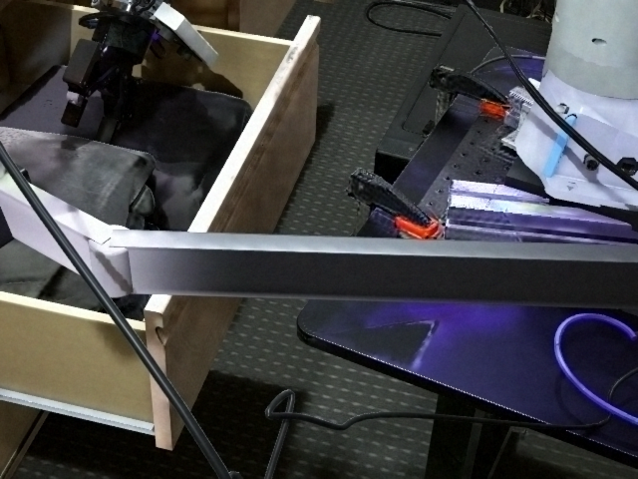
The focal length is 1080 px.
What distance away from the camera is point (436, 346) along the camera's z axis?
99.9 centimetres

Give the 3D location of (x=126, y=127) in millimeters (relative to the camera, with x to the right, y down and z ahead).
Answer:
(-261, -152, 1456)

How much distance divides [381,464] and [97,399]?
78.0cm

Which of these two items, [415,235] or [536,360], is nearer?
[536,360]

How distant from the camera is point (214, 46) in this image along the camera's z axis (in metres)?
1.532

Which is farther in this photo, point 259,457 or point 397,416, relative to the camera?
point 259,457

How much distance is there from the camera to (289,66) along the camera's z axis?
138.0cm

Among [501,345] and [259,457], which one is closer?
[501,345]

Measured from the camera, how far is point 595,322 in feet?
3.381

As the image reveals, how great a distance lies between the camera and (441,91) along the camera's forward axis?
1.305m

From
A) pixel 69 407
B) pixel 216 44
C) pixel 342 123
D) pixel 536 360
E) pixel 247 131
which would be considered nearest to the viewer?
pixel 536 360

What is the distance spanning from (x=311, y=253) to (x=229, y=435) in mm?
1355

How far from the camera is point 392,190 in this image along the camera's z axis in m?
1.110

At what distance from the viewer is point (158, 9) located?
129.6 centimetres

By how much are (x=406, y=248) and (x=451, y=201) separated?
1.746 feet

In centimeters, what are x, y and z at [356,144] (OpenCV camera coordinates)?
(8.8, -22.4, 253.0)

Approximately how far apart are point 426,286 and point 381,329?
456 mm

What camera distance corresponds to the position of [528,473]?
181.7 cm

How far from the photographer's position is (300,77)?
1442 mm

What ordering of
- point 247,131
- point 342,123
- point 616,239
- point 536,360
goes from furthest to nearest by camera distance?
point 342,123 > point 247,131 > point 616,239 > point 536,360

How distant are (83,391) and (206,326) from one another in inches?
5.96

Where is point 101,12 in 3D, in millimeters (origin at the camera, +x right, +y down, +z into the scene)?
(-266, -277, 1316)

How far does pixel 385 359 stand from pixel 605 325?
0.719 ft
